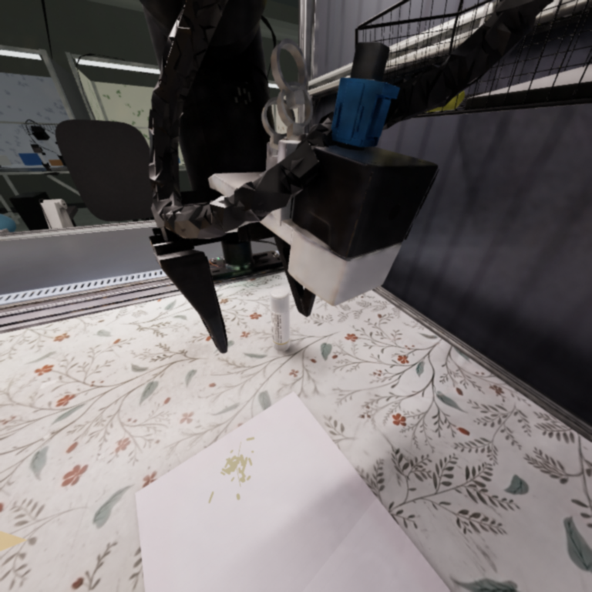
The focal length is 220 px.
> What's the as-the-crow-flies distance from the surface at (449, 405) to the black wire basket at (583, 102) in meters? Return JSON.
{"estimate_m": 0.267}
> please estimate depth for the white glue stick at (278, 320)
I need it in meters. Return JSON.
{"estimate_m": 0.282}
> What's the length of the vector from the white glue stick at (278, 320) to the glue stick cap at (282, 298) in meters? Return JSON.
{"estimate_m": 0.033}
